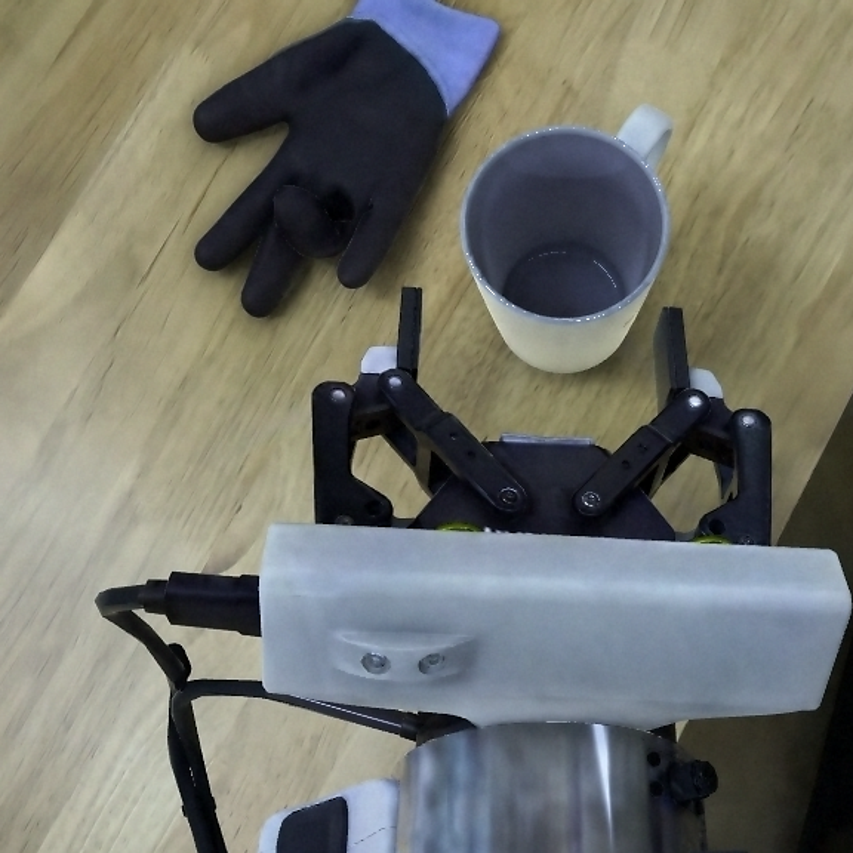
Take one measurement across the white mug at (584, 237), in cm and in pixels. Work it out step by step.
True span: about 8.4 cm
Edges: (460, 232), (669, 241)
Span in pixels = sqrt((669 - 460)^2 + (241 - 232)^2) = 209 px
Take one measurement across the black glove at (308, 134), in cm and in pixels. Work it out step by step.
True span: about 11.5 cm
Edges: (219, 88), (418, 191)
Span in pixels = sqrt((418 - 219)^2 + (191 - 88)^2) = 224 px
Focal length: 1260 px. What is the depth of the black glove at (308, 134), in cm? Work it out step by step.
Distance from the camera = focal length * true span / span in pixels = 1260 * 11.5 / 224 = 64.7 cm
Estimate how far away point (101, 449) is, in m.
0.62
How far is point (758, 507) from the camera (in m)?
0.40
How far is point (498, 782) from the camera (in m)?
0.31
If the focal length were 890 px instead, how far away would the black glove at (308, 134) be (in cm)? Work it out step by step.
Distance from the camera = focal length * true span / span in pixels = 890 * 11.5 / 224 = 45.7 cm
